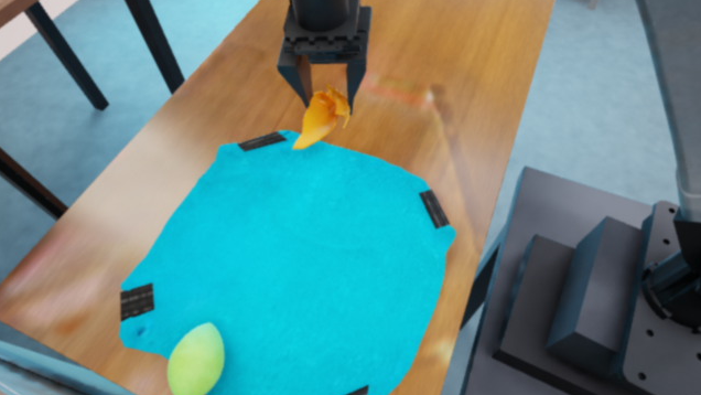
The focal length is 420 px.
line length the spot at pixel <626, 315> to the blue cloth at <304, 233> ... 13 inches
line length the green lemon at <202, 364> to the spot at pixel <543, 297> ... 15 inches
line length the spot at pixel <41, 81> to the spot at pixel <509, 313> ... 78 inches
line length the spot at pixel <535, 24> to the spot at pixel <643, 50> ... 58 inches
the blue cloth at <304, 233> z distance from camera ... 19 inches
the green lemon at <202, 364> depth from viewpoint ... 14 inches
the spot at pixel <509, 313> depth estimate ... 19 inches
